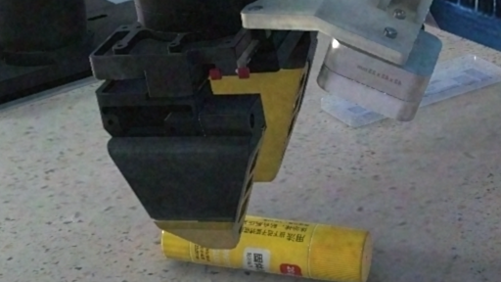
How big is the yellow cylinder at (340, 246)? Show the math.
Actual size: about 2.5 cm
Edge pixels: (337, 281), (343, 227)
Size in the image = sqrt((343 - 337)^2 + (281 - 227)^2) = 54 px
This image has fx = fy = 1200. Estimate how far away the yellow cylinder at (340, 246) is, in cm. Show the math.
Distance = focal length * actual size / size in the image = 1200 * 2.5 / 54 = 55.6 cm
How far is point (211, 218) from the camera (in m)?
0.482
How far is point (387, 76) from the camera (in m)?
0.466
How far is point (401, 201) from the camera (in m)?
0.629
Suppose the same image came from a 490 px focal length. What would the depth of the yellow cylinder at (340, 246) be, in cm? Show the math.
Distance = focal length * actual size / size in the image = 490 * 2.5 / 54 = 22.7 cm
